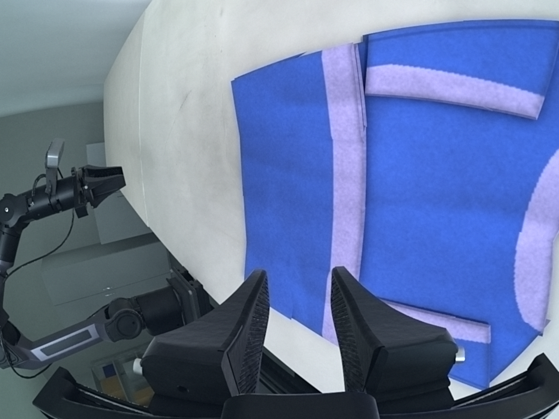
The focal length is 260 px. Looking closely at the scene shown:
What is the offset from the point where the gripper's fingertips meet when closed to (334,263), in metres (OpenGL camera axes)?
(0.037, -0.010, -0.093)

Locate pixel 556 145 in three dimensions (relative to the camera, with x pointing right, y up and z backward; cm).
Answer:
(15.0, 3.5, -8.1)

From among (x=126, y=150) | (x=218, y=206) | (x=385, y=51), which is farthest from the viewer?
(x=126, y=150)

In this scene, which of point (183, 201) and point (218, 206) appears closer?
point (218, 206)

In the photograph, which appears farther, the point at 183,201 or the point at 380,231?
the point at 183,201

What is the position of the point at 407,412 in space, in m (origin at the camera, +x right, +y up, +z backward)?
(0.032, -0.051, -0.047)

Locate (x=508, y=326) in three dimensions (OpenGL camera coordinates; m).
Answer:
(0.151, -0.077, -0.113)

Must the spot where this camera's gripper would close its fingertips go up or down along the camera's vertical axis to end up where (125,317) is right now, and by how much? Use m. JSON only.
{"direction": "down", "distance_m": 0.162}

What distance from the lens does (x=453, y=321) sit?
14.2cm

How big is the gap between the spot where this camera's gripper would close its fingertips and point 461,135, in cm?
12.8

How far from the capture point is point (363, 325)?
6.6cm

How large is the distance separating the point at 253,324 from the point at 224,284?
1.141ft

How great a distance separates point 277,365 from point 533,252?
17.18 inches

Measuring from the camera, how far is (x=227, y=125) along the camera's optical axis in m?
0.317

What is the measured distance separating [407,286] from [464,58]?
0.521 ft

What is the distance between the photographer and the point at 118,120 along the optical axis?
100.0cm

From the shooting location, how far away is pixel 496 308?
12.1 centimetres

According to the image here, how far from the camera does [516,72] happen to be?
0.087 meters

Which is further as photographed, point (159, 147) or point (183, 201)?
point (159, 147)

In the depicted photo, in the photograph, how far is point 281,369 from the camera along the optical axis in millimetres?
408

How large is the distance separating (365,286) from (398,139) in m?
0.119

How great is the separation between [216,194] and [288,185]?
0.162 m

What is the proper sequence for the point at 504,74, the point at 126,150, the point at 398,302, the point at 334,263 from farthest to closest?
1. the point at 126,150
2. the point at 334,263
3. the point at 398,302
4. the point at 504,74

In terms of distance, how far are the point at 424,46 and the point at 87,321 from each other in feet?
2.019

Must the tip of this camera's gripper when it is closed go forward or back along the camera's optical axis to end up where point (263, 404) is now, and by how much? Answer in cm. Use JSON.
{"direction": "back", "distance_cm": 9.5}

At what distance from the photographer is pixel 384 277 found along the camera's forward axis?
187 mm

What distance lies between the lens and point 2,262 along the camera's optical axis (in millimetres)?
259
